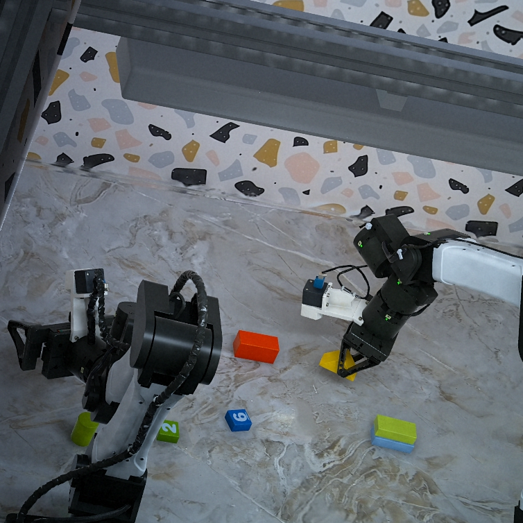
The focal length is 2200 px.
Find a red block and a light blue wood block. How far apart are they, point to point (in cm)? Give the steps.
Red block: at (252, 349), depth ≈ 311.0 cm
Light blue wood block: at (377, 439), depth ≈ 307.7 cm
Difference in the image plane ≈ 21.6 cm
Depth difference = 311.0 - 307.7 = 3.3 cm
Straight-line distance = √(difference in the image plane² + depth difference²) = √(21.6² + 3.3²) = 21.9 cm
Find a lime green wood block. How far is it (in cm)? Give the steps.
Pixel: (390, 431)
Edges: (373, 424), (416, 434)
Span in the image = √((416 - 373)² + (434 - 424)²) = 44 px
Physical span ≈ 6.1 cm
Depth = focal length · physical span / span in the image = 2200 · 6.1 / 44 = 305.0 cm
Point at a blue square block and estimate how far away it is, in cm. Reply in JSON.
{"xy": [243, 423], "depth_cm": 299.8}
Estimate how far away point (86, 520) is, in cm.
266.1
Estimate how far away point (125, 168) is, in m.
3.35
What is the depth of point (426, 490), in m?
3.06
